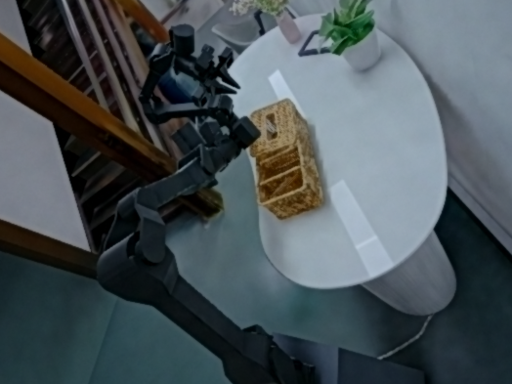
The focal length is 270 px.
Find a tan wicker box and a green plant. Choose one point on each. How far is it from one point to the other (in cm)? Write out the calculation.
Tan wicker box: at (306, 193), depth ≈ 60.4 cm
Green plant: at (364, 42), depth ≈ 71.1 cm
Offset across the image ≈ 42.5 cm
Depth offset = 71.1 − 60.4 = 10.7 cm
Distance = √(offset across the image² + depth offset²) = √(42.5² + 10.7²) = 43.8 cm
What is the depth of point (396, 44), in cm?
76.1
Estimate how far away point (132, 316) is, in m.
2.05
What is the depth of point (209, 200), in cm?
191.7
